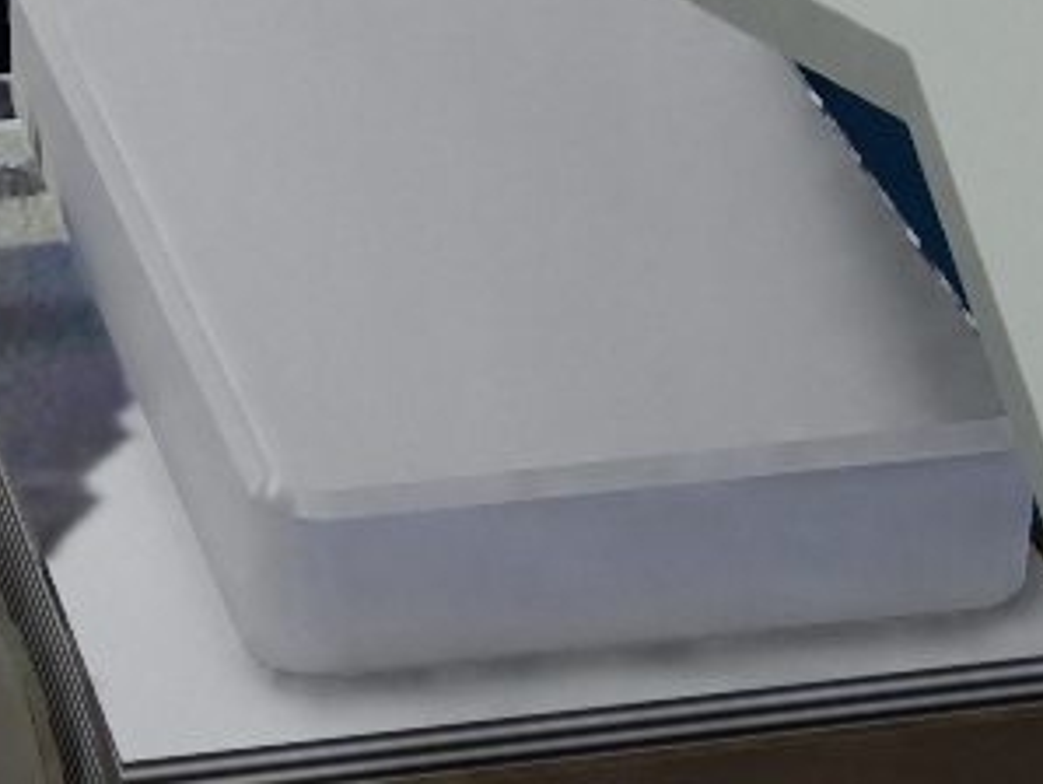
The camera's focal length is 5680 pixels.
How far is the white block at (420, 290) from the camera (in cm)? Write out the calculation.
True size ≈ 23.1 cm
Endpoints: (109, 331), (905, 227)
Size in pixels = √((905 − 109)² + (331 − 227)²) = 803 px
Depth = focal length × true size ÷ size in pixels = 5680 × 23.1 ÷ 803 = 163.4 cm
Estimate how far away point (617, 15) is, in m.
1.734
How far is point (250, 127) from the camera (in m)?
1.688
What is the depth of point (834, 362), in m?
1.552
